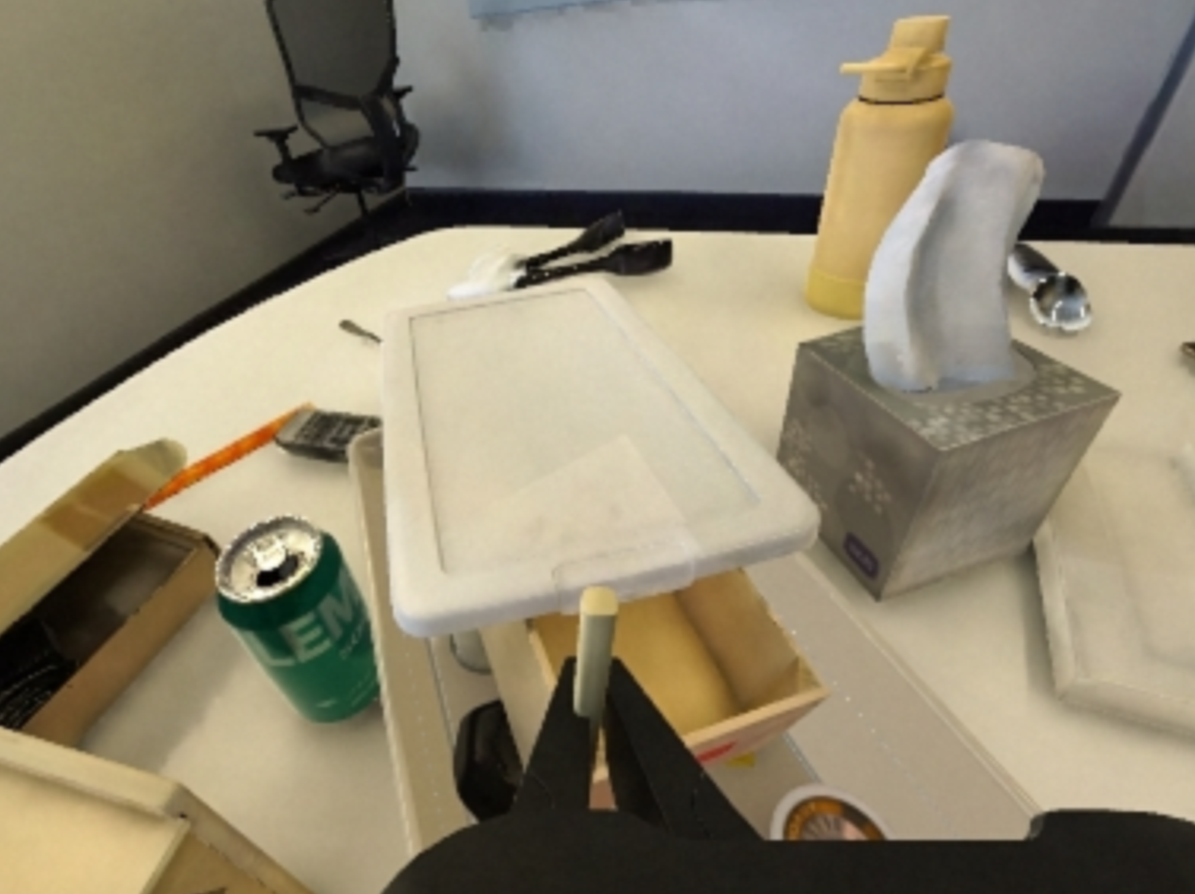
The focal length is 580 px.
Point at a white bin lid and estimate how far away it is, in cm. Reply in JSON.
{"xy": [553, 448], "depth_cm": 33.2}
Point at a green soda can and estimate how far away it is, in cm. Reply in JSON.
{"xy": [267, 607], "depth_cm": 28.1}
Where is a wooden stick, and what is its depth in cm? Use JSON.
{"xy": [591, 613], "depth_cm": 9.3}
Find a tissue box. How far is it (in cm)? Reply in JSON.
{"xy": [917, 477], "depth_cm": 30.5}
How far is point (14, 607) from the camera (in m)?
0.314
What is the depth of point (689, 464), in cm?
31.0
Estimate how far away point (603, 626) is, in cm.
9.4
